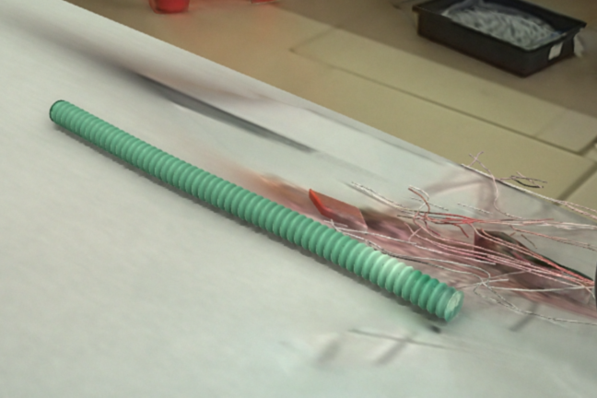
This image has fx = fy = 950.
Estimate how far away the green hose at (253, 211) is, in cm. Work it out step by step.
Physical span ≈ 2.3 cm
Edge pixels: (248, 222), (261, 196)
Span in the image = √((261 − 248)² + (222 − 196)²) = 29 px
Depth = focal length × physical span ÷ span in the image = 950 × 2.3 ÷ 29 = 75.3 cm
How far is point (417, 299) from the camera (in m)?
0.66
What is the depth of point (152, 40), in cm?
104.5
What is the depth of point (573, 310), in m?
0.67
